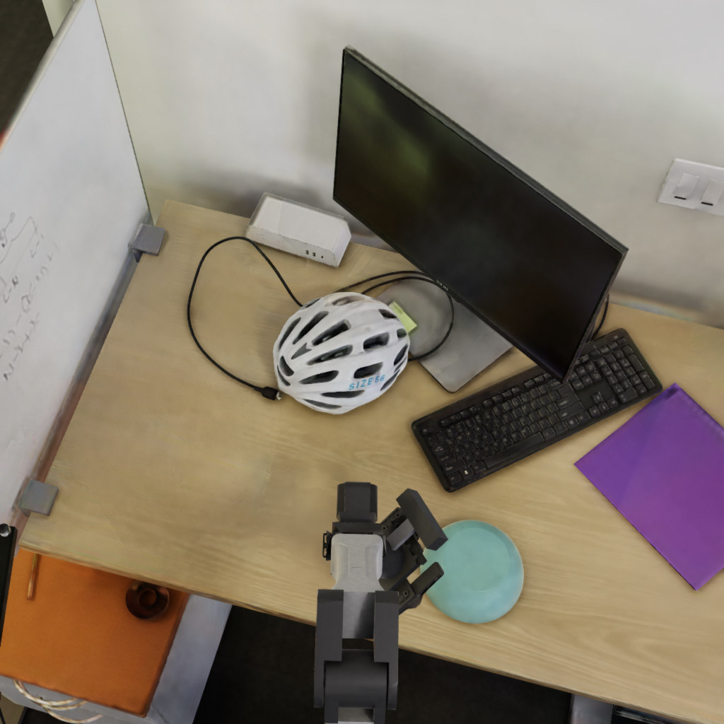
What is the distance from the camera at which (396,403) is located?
1845 mm

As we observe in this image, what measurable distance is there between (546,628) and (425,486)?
30.8 cm

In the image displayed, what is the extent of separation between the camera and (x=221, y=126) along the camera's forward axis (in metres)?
1.930

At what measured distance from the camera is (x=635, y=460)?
1798 millimetres

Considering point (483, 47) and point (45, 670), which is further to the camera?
point (45, 670)

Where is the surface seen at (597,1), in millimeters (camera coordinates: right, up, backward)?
(334, 511, -1467)

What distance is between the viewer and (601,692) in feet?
5.297

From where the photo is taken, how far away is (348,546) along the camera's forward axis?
128.4 centimetres

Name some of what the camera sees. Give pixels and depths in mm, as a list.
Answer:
- purple folder (682, 474): 1786 mm
- white bike helmet (368, 342): 1795 mm
- white rectangular box (325, 238): 1939 mm
- black keyboard (488, 430): 1798 mm
- black computer monitor (518, 259): 1560 mm
- black cable (271, 394): 1834 mm

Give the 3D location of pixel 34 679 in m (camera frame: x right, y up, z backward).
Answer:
(-0.575, -0.557, -1.817)

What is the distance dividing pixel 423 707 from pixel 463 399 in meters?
0.890

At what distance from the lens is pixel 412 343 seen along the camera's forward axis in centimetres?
189.4

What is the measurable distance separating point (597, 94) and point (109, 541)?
3.503 ft

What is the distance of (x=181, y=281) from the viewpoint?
6.421 ft

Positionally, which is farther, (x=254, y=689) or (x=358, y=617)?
(x=254, y=689)

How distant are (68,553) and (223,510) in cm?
26.1

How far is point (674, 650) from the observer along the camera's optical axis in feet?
5.409

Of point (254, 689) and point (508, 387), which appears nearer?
point (508, 387)
